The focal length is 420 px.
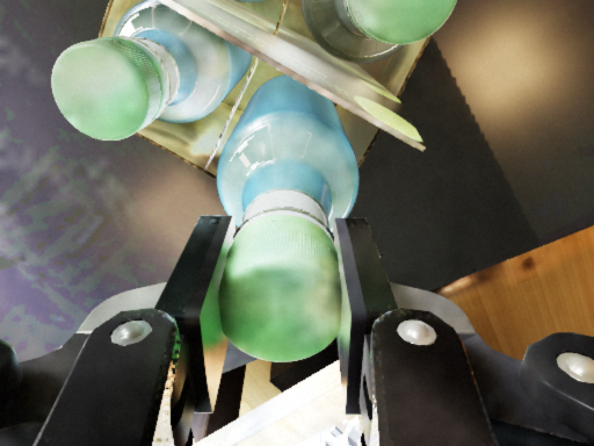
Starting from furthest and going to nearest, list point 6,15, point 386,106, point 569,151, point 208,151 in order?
point 569,151, point 6,15, point 208,151, point 386,106

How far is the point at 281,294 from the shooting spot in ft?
0.252

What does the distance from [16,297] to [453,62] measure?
1.240 feet

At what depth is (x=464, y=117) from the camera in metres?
0.277

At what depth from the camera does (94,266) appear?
0.331 metres

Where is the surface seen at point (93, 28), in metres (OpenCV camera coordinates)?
(-0.124, -0.118, 0.253)

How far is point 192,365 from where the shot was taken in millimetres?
67

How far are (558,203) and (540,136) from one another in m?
0.057

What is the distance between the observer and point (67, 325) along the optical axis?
35.9cm

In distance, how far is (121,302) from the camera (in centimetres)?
7.0

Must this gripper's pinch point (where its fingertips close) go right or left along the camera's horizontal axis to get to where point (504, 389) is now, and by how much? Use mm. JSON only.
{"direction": "right", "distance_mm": 30}

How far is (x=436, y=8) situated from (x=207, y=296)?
8.5 cm

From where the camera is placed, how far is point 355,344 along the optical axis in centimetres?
6.5

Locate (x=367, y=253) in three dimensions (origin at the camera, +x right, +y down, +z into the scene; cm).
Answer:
(1.3, 0.6, 7.9)

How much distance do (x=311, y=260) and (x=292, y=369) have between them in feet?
3.596

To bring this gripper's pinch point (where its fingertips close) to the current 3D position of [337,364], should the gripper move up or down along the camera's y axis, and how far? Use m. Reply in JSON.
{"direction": "down", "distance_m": 0.109}

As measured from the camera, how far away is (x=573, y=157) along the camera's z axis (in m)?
0.289

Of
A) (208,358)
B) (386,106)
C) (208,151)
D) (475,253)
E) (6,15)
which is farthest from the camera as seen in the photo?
(475,253)

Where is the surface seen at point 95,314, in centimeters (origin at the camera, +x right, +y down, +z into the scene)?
(-3.3, 1.5, 6.8)

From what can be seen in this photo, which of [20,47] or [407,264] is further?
[407,264]

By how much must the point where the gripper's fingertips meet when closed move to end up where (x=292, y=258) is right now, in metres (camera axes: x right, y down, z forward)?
(0.002, -0.001, -0.027)

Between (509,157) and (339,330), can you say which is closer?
(339,330)

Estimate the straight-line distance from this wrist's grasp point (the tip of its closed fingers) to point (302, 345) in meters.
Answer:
0.026

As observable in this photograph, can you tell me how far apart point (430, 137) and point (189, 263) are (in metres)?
0.244

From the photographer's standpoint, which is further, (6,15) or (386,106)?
(6,15)

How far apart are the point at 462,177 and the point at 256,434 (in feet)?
0.866

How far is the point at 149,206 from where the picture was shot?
0.307 m
